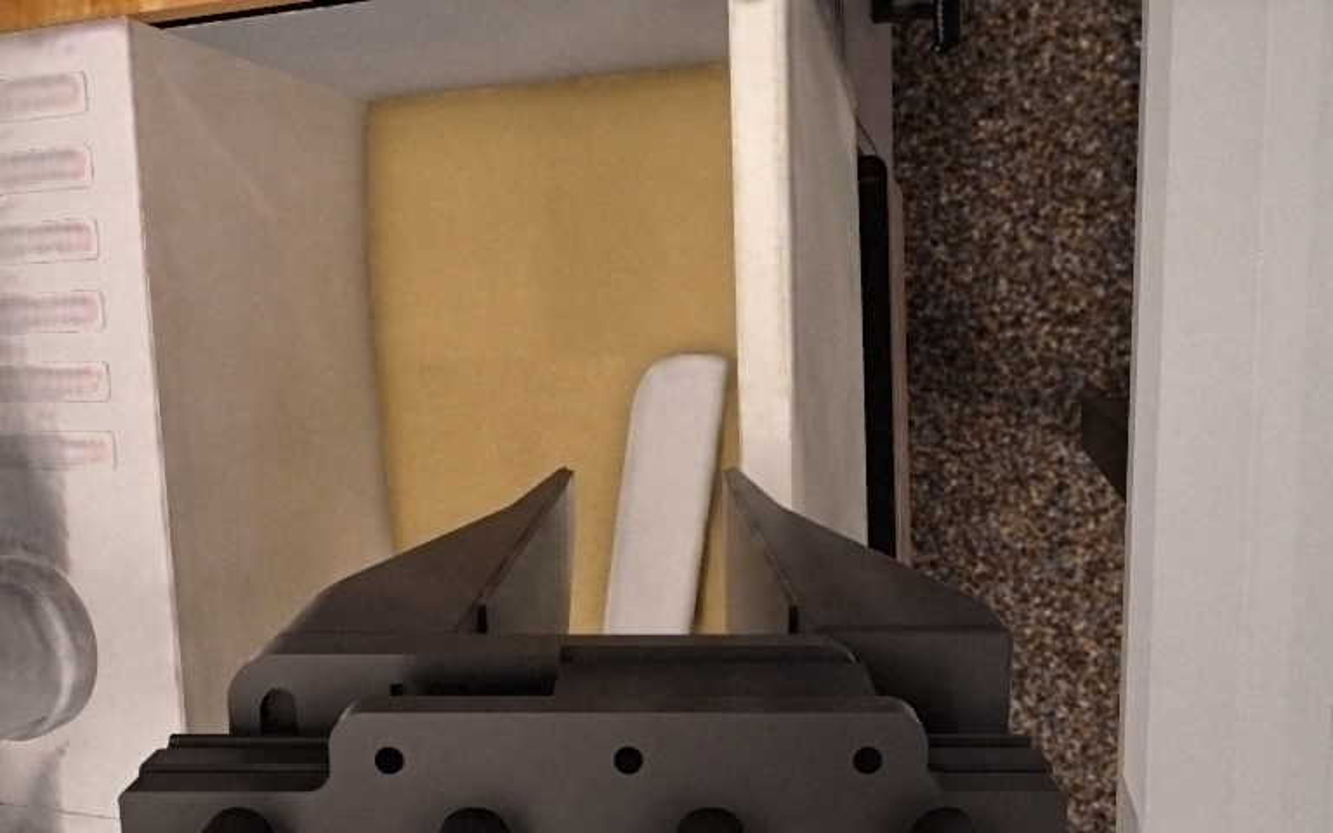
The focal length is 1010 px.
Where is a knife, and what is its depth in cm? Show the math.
Pixel: (637, 583)
Endpoints: (621, 487), (709, 499)
Size in pixels = sqrt((709 - 621)^2 + (499 - 487)^2) = 89 px
Actual size: about 2.9 cm
Distance from the camera = focal length * actual size / size in pixels = 1010 * 2.9 / 89 = 32.9 cm
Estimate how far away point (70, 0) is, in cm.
24.9
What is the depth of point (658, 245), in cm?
31.5
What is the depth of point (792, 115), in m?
0.225
